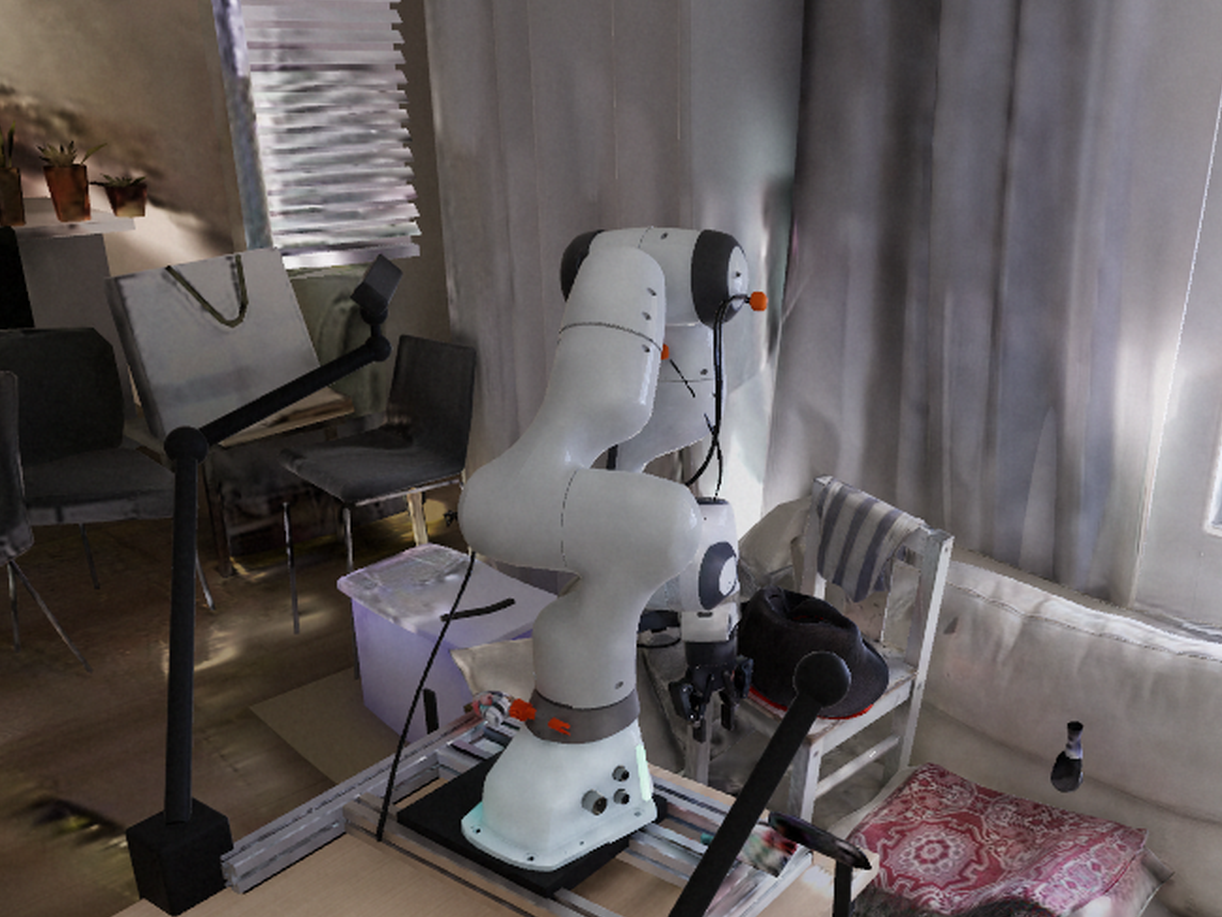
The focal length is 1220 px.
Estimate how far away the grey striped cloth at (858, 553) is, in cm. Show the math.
Actual size ≈ 16.0 cm
Edge pixels: (842, 589), (883, 502)
Apparent size = √((883 - 842)² + (589 - 502)²) = 96 px
Depth = focal length × actual size / apparent size = 1220 × 16.0 / 96 = 203.3 cm
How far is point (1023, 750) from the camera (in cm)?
200.0
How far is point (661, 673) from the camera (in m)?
2.136
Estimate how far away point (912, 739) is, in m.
2.081
